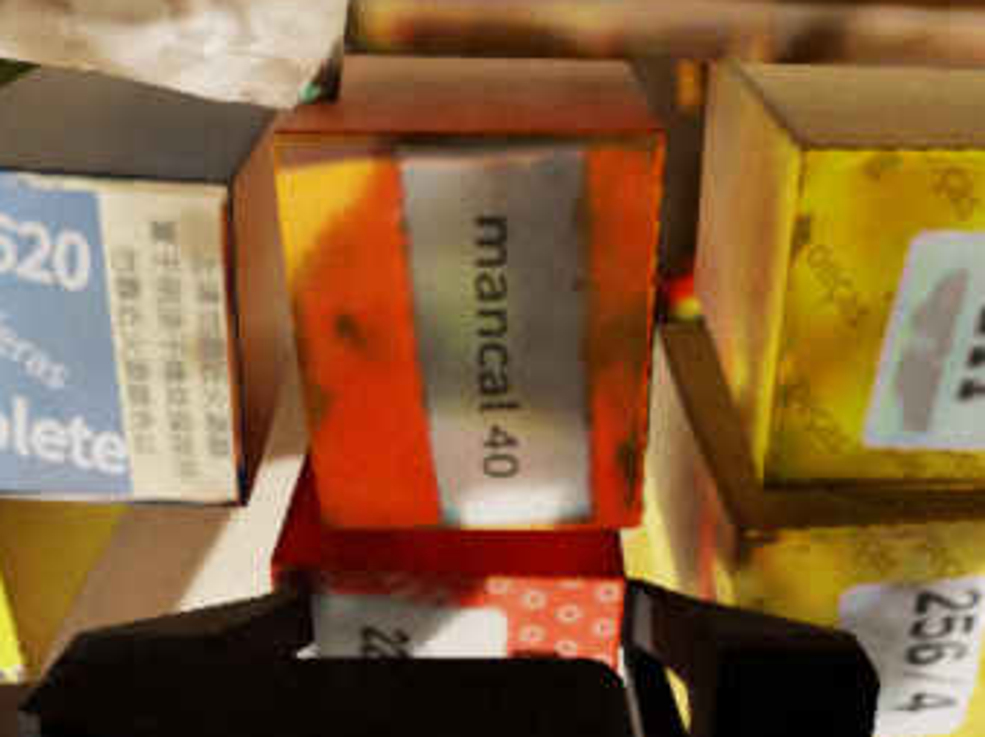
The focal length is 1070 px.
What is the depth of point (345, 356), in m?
0.156
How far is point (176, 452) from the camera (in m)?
0.183
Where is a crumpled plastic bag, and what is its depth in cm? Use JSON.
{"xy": [295, 21], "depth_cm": 14.7}
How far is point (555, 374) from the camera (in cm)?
15.7
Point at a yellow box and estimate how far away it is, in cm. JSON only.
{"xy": [887, 310], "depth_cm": 16.4}
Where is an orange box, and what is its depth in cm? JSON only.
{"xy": [418, 388], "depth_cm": 15.9}
